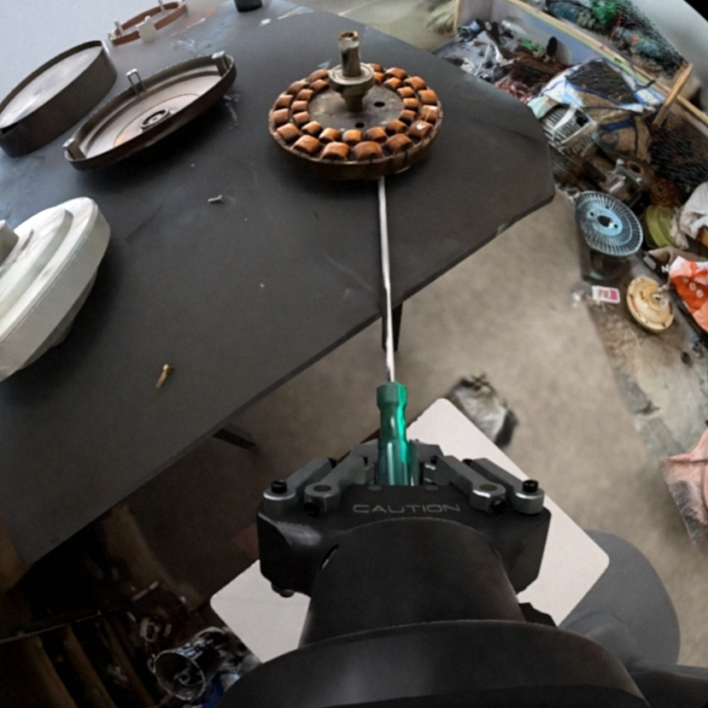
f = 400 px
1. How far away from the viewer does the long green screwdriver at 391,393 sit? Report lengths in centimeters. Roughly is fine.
Looks like 23 centimeters.
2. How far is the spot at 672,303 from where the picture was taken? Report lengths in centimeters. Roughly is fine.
Approximately 103 centimeters.
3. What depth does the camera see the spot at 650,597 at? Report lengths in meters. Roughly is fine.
Maybe 0.54 meters.
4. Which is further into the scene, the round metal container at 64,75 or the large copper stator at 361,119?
The round metal container is deeper.
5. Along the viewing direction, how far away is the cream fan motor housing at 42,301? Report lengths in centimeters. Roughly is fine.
The camera is 20 centimeters from the cream fan motor housing at 42,301.
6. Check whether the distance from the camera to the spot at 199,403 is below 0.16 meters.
No.
